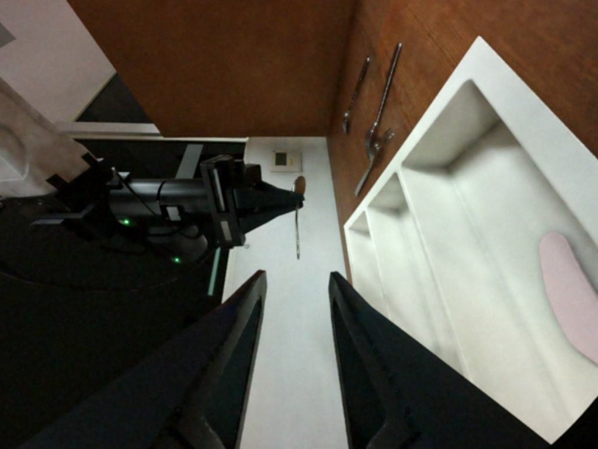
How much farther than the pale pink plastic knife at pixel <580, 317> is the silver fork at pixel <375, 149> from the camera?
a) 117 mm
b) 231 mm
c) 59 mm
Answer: b) 231 mm
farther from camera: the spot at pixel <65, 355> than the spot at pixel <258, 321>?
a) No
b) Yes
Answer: b) Yes
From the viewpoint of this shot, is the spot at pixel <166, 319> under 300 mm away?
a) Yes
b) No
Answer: b) No
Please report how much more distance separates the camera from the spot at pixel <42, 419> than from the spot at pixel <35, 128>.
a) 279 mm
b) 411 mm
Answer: a) 279 mm
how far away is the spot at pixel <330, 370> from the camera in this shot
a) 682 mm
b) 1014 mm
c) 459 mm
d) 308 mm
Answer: c) 459 mm
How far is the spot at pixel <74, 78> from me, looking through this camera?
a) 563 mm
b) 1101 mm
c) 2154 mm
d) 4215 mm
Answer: b) 1101 mm
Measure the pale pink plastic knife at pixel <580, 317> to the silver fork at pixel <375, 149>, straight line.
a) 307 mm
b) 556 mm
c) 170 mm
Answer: a) 307 mm
